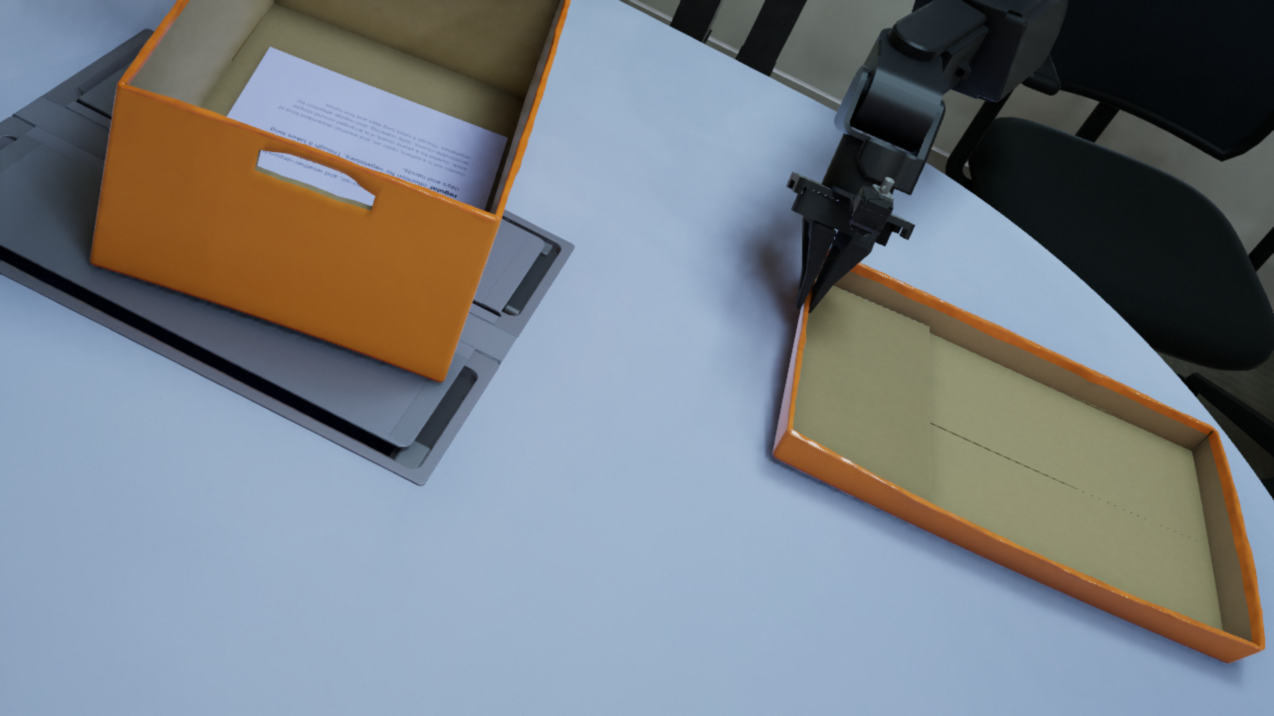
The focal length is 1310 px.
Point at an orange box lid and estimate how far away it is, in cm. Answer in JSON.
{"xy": [1151, 545], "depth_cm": 108.1}
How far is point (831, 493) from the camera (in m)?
0.99
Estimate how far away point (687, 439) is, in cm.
97.4
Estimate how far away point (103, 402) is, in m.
0.81
